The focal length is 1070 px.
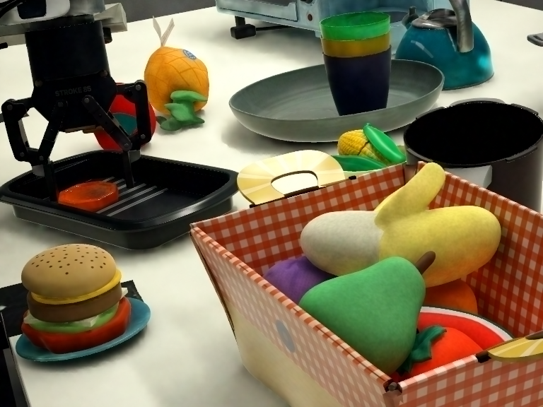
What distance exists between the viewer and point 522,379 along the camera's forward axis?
20.70 inches

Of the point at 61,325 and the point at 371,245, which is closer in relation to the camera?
the point at 371,245

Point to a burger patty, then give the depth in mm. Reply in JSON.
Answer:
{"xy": [85, 309], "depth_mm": 754}

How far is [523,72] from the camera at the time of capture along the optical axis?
133.7 cm

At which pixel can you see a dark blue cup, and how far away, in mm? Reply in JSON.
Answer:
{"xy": [368, 92], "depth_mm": 1160}

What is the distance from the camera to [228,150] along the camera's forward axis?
1.185 m

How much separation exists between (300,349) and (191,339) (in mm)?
192

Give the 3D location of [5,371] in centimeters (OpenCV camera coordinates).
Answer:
(-23.7, 15.0, 95.1)

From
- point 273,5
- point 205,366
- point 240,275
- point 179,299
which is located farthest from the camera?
point 273,5

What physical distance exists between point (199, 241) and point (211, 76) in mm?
855

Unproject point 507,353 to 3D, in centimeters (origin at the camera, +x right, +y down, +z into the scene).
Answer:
(10.8, 6.9, 49.0)

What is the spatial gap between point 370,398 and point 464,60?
2.738 ft

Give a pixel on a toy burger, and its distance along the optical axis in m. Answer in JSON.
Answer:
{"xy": [55, 278], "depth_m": 0.749}

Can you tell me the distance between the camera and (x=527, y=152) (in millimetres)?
818

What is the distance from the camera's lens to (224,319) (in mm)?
796

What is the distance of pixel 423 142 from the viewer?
91.0cm

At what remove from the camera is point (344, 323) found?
1.894 feet

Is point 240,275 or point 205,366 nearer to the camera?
point 240,275

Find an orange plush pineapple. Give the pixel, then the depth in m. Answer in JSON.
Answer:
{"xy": [170, 82], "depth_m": 1.297}

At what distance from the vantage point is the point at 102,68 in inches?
40.43

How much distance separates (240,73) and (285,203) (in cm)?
80.5
